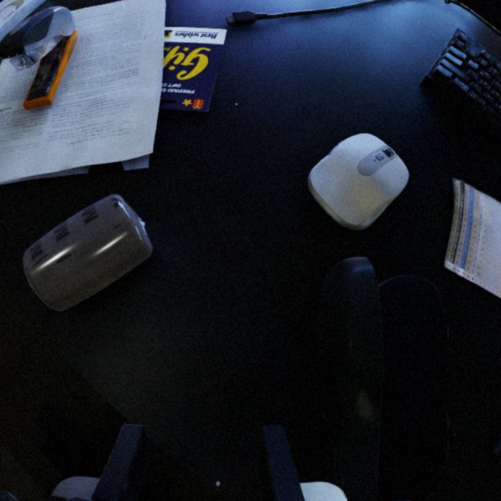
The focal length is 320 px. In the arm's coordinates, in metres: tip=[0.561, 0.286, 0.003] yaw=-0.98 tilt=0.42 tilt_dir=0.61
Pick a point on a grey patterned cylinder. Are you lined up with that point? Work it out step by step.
Grey patterned cylinder: pixel (120, 245)
Where the gripper would land: (211, 402)
Gap right in the picture ≈ -0.052 m
Gap up in the picture ≈ 0.094 m
Picture right, in the arm's axes = (cos(yaw), sin(yaw)) = (cos(-0.98), sin(-0.98)) = (0.557, -0.830)
Picture up, in the arm's axes = (-sin(yaw), cos(yaw)) = (0.830, 0.557)
Move = gap right · picture right + gap up · picture up = -0.052 · (0.557, -0.830) + 0.094 · (0.830, 0.557) = (0.049, 0.096) m
Goal = tip + move = (0.561, 0.286) + (0.049, 0.096) = (0.610, 0.382) m
Length of the move = √(0.049² + 0.096²) = 0.108 m
Lined up (within 0.02 m)? 0.108 ≥ 0.02, so no
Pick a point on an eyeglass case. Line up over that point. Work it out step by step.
Eyeglass case: pixel (404, 372)
Where the gripper would land: (211, 402)
Gap right in the picture ≈ 0.110 m
Gap up in the picture ≈ 0.014 m
Picture right, in the arm's axes = (cos(yaw), sin(yaw)) = (cos(-0.98), sin(-0.98)) = (0.557, -0.830)
Picture up, in the arm's axes = (-sin(yaw), cos(yaw)) = (0.830, 0.557)
Move = gap right · picture right + gap up · picture up = 0.110 · (0.557, -0.830) + 0.014 · (0.830, 0.557) = (0.073, -0.084) m
Goal = tip + move = (0.561, 0.286) + (0.073, -0.084) = (0.634, 0.202) m
Length of the move = √(0.073² + (-0.084)²) = 0.111 m
Lined up already (within 0.02 m)? 0.111 ≥ 0.02, so no
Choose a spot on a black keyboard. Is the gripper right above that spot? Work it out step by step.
Black keyboard: pixel (467, 68)
Where the gripper would land: (211, 402)
Gap right in the picture ≈ 0.302 m
Gap up in the picture ≈ 0.310 m
Picture right, in the arm's axes = (cos(yaw), sin(yaw)) = (cos(-0.98), sin(-0.98)) = (0.557, -0.830)
Picture up, in the arm's axes = (-sin(yaw), cos(yaw)) = (0.830, 0.557)
Move = gap right · picture right + gap up · picture up = 0.302 · (0.557, -0.830) + 0.310 · (0.830, 0.557) = (0.426, -0.078) m
Goal = tip + move = (0.561, 0.286) + (0.426, -0.078) = (0.987, 0.208) m
Length of the move = √(0.426² + (-0.078)²) = 0.433 m
Lined up (within 0.02 m)? 0.433 ≥ 0.02, so no
